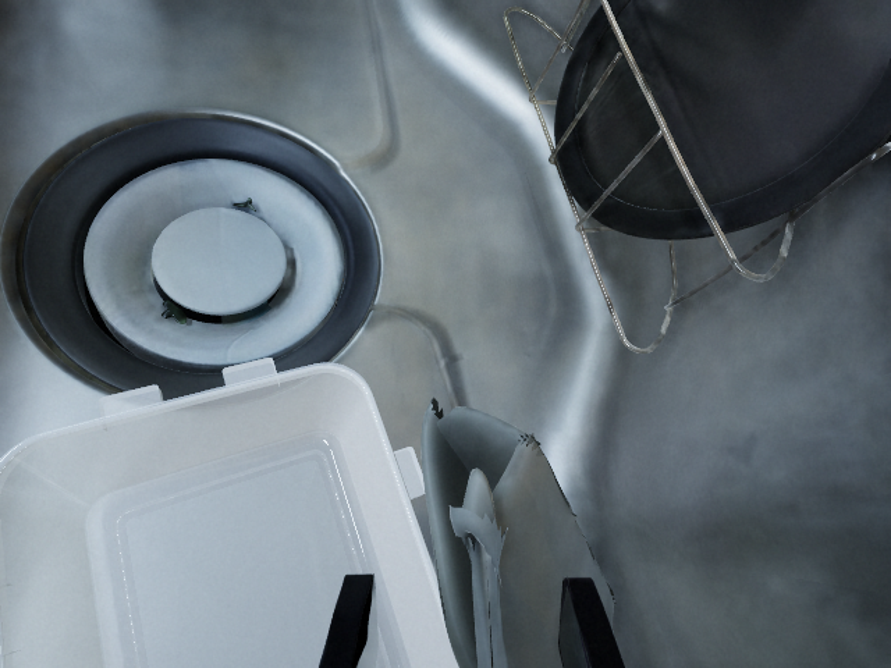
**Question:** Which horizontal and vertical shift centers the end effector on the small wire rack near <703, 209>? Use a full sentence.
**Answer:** Getting the TCP in line with the small wire rack near <703, 209> takes 9.5 cm right and 8.6 cm up.

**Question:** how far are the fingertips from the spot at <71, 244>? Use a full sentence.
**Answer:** Measured from the fingertips, the spot at <71, 244> is 28.6 cm away.

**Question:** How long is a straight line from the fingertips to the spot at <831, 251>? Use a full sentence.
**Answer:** The straight-line distance between the gripper tips and the spot at <831, 251> is 18.5 cm.

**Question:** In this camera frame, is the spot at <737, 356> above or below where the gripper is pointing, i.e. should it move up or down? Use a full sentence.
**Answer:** To point straight at the spot at <737, 356>, the robot's hand shifts in its camera picture up.

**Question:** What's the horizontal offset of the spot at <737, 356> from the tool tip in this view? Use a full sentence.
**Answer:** Measured sideways from the fingers, the position of the spot at <737, 356> is 11.7 cm right.

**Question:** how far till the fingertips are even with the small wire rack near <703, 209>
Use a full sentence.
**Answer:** Only counting the approach direction, the small wire rack near <703, 209> is forward of the fingertip plane by 10.5 cm.

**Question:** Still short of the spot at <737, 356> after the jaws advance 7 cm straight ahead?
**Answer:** Yes.

